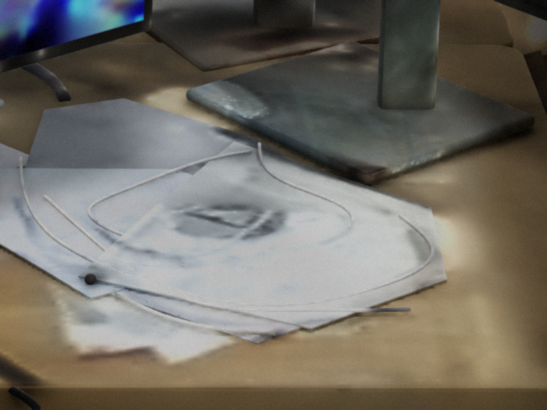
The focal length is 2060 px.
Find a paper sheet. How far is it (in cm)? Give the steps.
Pixel: (252, 238)
Opposite edges: (151, 208), (444, 271)
Span in the image = √((444 - 151)² + (271 - 208)²) = 300 px
True span ≈ 24.3 cm
Distance from the camera = focal length · true span / span in the image = 2060 · 24.3 / 300 = 166.9 cm
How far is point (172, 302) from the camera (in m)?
1.510
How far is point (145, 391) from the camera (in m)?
1.407
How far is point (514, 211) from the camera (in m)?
1.667
